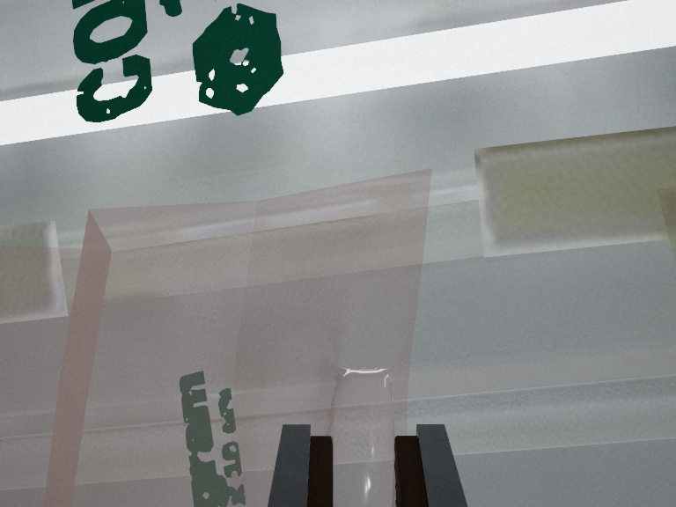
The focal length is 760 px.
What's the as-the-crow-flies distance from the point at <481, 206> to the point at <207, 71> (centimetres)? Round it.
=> approx. 9 centimeters
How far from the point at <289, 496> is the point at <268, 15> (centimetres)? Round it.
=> approx. 16 centimeters
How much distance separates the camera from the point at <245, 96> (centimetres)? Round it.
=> approx. 21 centimeters
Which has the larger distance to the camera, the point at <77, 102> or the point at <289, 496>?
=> the point at <77, 102>
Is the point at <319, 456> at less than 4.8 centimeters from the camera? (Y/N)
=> N
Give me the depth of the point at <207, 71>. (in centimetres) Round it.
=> approx. 21 centimeters
